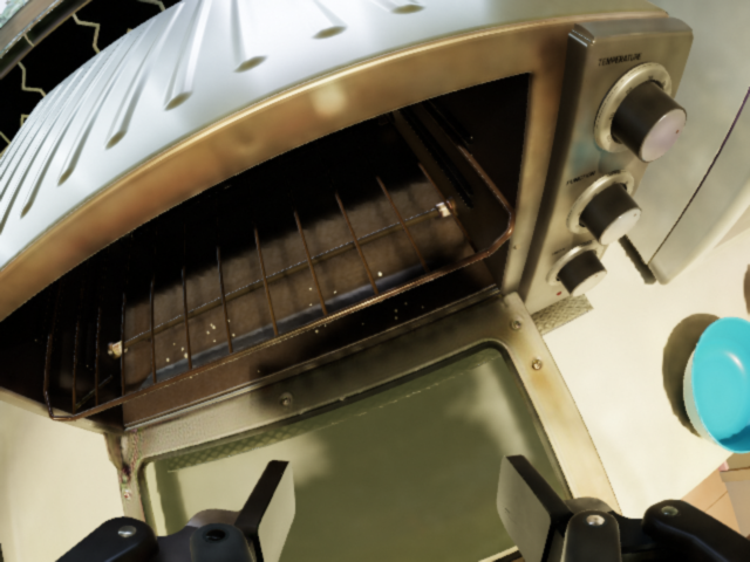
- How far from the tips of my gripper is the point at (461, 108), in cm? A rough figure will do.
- about 18 cm
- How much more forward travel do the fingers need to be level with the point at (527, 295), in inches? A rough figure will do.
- about 5 in
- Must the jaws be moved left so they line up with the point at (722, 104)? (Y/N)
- N
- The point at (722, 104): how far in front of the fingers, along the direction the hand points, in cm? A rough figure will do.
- about 3 cm
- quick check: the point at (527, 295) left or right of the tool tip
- right
